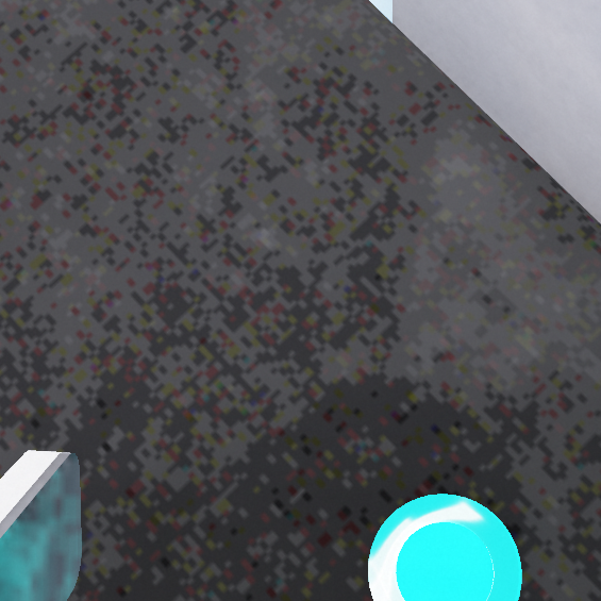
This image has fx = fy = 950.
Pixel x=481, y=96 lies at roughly 0.351 m from the camera.
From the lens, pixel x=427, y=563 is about 0.178 m away.
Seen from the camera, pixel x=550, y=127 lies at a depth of 0.321 m.
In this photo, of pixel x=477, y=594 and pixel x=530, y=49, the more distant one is pixel x=530, y=49.
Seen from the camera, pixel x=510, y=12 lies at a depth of 0.287 m.
